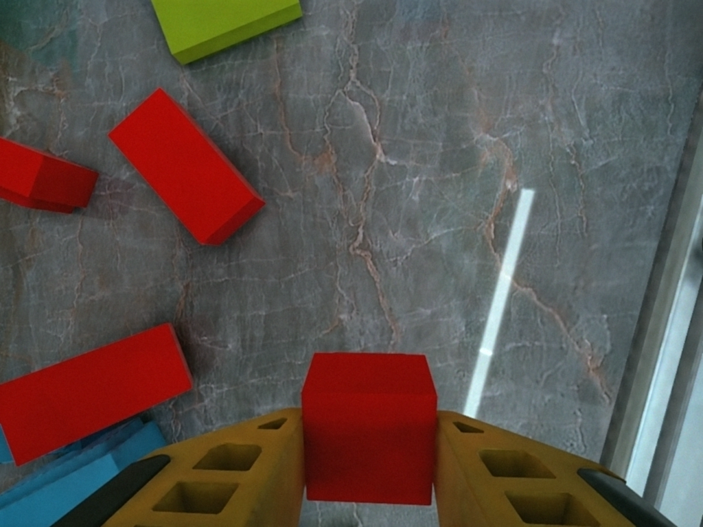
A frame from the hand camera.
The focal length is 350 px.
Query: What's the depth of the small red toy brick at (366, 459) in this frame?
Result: Roughly 3.3 inches
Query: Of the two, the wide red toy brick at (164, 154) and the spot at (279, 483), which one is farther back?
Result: The wide red toy brick at (164, 154)
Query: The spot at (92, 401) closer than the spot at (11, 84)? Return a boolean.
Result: True
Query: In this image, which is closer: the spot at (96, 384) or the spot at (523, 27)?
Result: The spot at (96, 384)
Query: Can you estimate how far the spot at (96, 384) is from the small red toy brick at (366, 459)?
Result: Roughly 4.9 inches
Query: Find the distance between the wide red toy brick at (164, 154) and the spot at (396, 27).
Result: Roughly 5.0 inches
